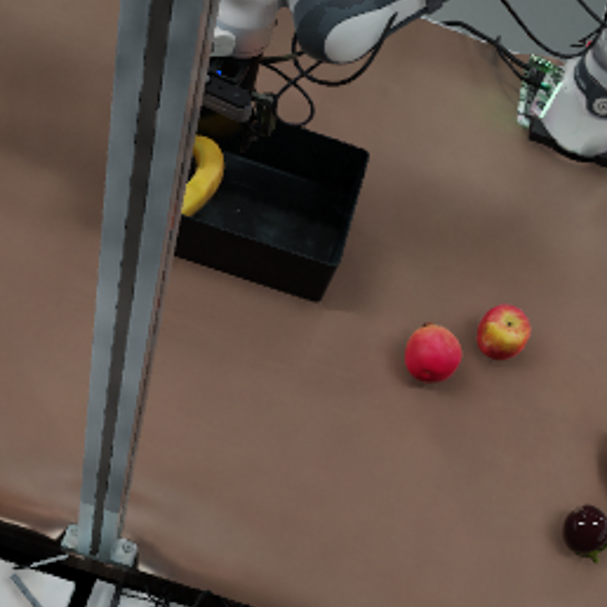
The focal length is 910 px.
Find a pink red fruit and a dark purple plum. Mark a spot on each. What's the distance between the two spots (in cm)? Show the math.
Pink red fruit: at (441, 358), depth ≈ 123.0 cm
Dark purple plum: at (591, 539), depth ≈ 116.0 cm
Offset in the image plane ≈ 29.3 cm
Depth offset = 123.0 - 116.0 = 7.0 cm
Straight-line distance = √(offset in the image plane² + depth offset²) = √(29.3² + 7.0²) = 30.1 cm
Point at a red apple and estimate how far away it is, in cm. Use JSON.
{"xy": [499, 321], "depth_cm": 129.6}
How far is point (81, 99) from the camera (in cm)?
140.3
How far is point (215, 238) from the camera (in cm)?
122.9
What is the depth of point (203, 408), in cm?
116.3
